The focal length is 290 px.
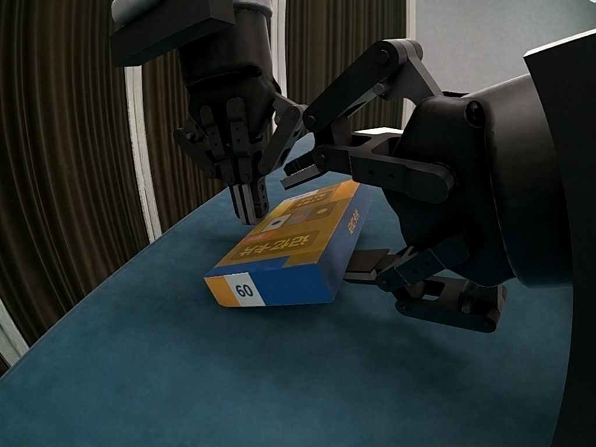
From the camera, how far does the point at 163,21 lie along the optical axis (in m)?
0.13

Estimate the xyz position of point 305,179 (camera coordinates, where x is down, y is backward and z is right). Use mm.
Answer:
(-23, -155, 4)

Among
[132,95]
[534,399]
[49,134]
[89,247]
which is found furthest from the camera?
[132,95]

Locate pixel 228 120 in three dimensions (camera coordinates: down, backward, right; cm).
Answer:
(-8.1, -21.8, -5.5)

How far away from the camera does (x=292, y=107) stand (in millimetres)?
195

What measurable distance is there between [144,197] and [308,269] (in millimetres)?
692

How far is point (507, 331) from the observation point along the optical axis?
15.5 cm

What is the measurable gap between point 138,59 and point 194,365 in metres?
0.20

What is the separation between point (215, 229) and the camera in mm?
291

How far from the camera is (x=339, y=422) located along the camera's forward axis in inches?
4.49

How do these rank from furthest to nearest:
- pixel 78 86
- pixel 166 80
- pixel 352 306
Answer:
1. pixel 166 80
2. pixel 78 86
3. pixel 352 306

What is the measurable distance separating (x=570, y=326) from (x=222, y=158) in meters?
0.31

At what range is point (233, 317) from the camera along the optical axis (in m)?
0.18

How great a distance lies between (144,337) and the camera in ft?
0.51

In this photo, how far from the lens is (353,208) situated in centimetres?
21.4

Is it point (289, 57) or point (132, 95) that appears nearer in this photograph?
point (132, 95)

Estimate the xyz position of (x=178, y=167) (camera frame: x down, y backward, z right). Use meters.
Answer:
(-0.156, -0.771, -0.334)

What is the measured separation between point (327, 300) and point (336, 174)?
1.130 ft

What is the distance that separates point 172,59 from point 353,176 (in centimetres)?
75.0

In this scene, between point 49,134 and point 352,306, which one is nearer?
point 352,306

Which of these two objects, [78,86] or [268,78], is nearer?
[268,78]

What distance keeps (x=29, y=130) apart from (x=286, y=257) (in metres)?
0.50

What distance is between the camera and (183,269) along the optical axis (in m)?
0.23
